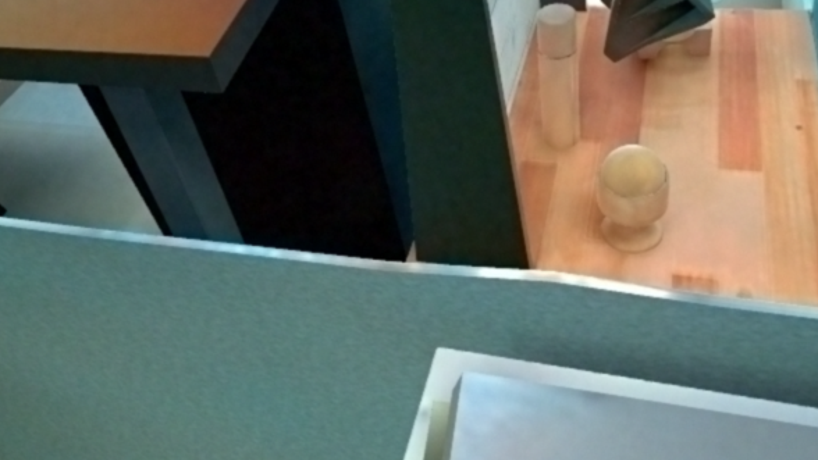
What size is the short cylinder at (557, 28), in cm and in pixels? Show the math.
Actual span ≈ 3.9 cm
Edges: (557, 4), (557, 56)
Span in pixels = 56 − 4 = 52 px
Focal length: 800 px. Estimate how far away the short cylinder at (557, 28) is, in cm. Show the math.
Distance = focal length × actual span / span in pixels = 800 × 3.9 / 52 = 60.0 cm
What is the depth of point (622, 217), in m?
0.54
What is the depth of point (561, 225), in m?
0.59
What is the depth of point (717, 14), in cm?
75.9
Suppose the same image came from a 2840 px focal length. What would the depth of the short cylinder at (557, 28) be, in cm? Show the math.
Distance = focal length × actual span / span in pixels = 2840 × 3.9 / 52 = 213.0 cm
